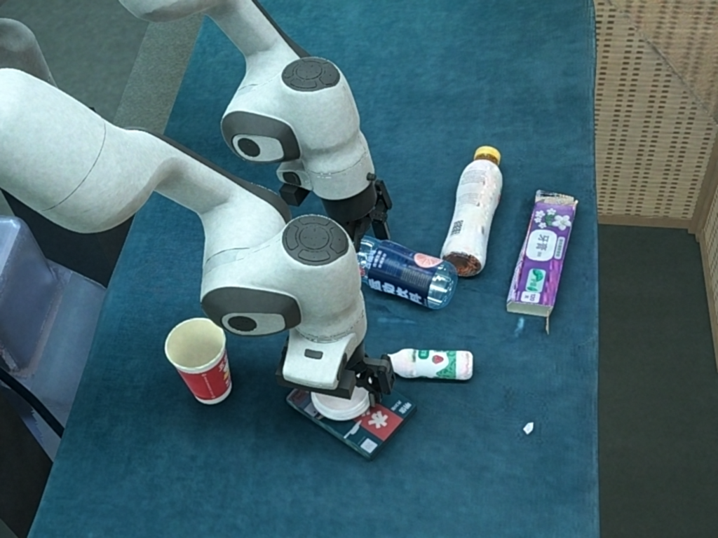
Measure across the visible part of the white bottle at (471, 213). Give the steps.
Actual size ≈ 5.6 cm
Edge pixels: (455, 209), (492, 219)
Apparent size = √((492 - 455)² + (219 - 209)²) = 38 px
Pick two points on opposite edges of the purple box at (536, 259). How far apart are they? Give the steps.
Actual size ≈ 6.3 cm
Edge pixels: (519, 256), (562, 265)
Apparent size = √((562 - 519)² + (265 - 256)²) = 44 px
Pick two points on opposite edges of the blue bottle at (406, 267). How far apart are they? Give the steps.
Actual size ≈ 6.6 cm
Edge pixels: (397, 294), (412, 250)
Apparent size = √((412 - 397)² + (294 - 250)²) = 46 px
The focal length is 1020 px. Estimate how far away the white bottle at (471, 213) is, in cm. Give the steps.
Distance from the camera = focal length · actual size / apparent size = 1020 · 5.6 / 38 = 150.3 cm
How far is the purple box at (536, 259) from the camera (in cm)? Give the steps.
Distance from the camera = focal length · actual size / apparent size = 1020 · 6.3 / 44 = 146.0 cm
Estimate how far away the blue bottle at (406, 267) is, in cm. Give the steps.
Distance from the camera = focal length · actual size / apparent size = 1020 · 6.6 / 46 = 146.3 cm
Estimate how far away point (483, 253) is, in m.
1.46
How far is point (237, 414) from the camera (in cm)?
138.5
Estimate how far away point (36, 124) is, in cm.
90.5
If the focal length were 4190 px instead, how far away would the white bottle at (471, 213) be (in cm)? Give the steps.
Distance from the camera = focal length · actual size / apparent size = 4190 · 5.6 / 38 = 617.5 cm
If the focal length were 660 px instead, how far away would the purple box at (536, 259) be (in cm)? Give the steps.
Distance from the camera = focal length · actual size / apparent size = 660 · 6.3 / 44 = 94.5 cm
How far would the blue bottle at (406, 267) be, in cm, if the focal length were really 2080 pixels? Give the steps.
Distance from the camera = focal length · actual size / apparent size = 2080 · 6.6 / 46 = 298.4 cm
